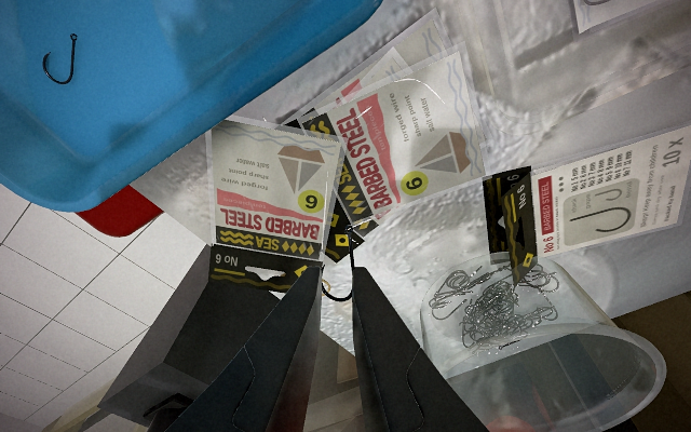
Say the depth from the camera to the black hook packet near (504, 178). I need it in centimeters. 17.2cm
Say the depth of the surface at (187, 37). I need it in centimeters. 13.6cm
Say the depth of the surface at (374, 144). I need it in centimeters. 15.3cm
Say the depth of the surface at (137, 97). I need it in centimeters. 15.1cm
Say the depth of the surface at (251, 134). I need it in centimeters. 14.7cm
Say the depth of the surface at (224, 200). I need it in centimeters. 16.8cm
